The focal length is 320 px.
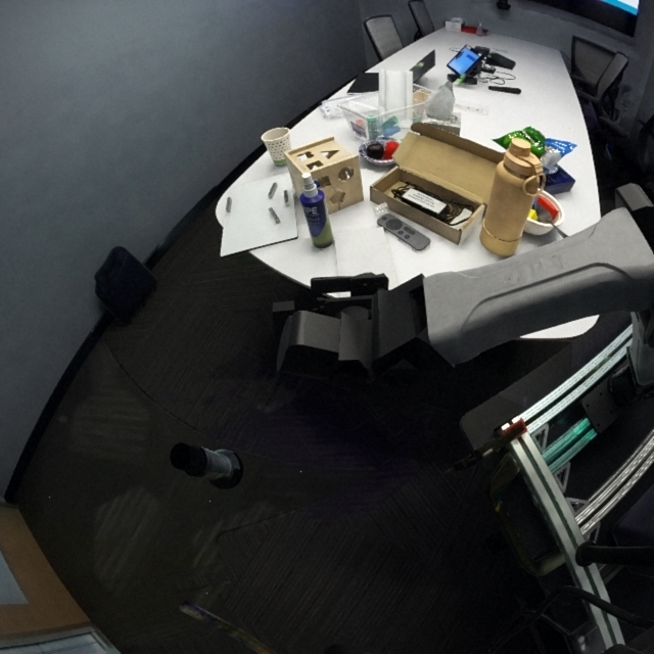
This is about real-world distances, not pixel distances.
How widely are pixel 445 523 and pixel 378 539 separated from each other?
10.22 inches

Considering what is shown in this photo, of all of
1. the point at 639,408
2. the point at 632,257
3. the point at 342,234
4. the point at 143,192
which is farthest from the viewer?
the point at 143,192

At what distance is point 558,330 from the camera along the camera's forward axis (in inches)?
20.90

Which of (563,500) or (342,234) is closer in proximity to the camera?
(563,500)

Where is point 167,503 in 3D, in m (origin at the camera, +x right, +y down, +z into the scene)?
(-0.732, 0.807, 1.202)

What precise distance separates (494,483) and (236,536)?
3.710 ft

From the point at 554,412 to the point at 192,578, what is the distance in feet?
4.813

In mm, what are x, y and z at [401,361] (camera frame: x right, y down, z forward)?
(58, 27, 249)

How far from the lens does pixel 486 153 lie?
652 millimetres

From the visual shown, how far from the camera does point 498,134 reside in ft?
2.954

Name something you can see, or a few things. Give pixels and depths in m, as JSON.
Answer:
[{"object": "small whiteboard", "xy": [244, 232], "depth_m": 0.793}, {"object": "beige water bottle", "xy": [513, 217], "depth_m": 0.538}, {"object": "dark gray remote control", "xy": [405, 228], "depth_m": 0.708}, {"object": "backpack", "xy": [124, 288], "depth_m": 1.600}]

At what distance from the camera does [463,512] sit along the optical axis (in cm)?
102.2

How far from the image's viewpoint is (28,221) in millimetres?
1085

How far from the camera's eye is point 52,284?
4.418ft

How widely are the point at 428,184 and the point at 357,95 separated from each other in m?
0.769

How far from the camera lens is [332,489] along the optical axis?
1157 mm

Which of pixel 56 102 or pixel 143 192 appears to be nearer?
pixel 56 102

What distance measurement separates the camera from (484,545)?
89.2 cm
